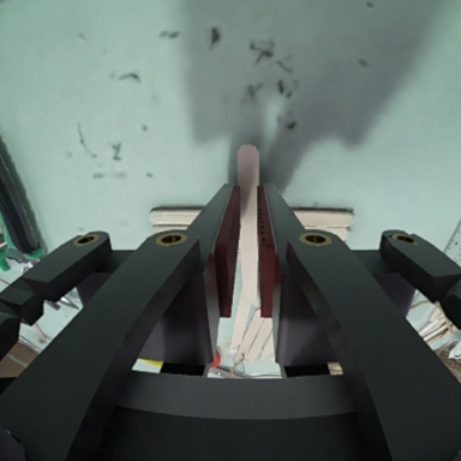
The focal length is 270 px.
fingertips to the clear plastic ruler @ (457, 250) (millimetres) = 162
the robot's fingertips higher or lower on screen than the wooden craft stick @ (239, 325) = higher
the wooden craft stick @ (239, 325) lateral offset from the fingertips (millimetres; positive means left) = +8
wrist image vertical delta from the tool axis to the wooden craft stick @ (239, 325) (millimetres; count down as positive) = +116
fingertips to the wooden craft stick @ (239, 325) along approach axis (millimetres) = 50
